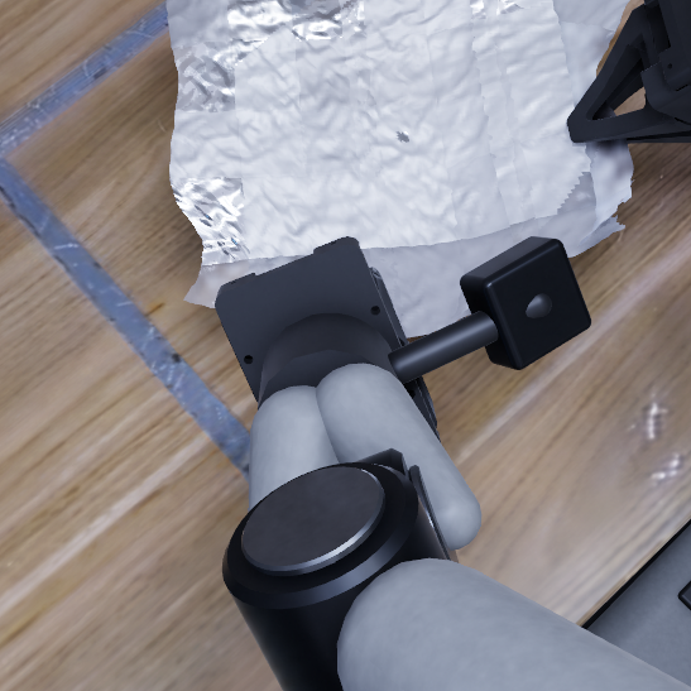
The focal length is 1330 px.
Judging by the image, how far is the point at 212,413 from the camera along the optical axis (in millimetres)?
789

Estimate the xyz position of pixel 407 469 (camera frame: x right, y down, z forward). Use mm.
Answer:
(22, 43, 473)

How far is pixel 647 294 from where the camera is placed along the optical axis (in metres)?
0.815

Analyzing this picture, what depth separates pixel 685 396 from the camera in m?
0.792

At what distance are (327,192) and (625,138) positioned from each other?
163 millimetres

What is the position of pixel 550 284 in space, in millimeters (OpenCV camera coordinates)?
(83, -25, 542)

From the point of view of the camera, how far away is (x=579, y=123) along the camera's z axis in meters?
0.710

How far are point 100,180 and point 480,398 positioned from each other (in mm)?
278

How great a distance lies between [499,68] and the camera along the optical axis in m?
0.750

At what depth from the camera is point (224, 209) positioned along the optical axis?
0.727 metres

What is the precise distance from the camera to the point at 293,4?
0.767m

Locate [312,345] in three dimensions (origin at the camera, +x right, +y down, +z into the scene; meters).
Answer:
(-0.013, 0.000, 0.518)

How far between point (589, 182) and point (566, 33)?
95 mm

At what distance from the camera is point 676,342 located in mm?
804

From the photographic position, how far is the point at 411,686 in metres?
0.344

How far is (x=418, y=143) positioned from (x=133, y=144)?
20.7 centimetres

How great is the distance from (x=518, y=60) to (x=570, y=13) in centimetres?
3.8
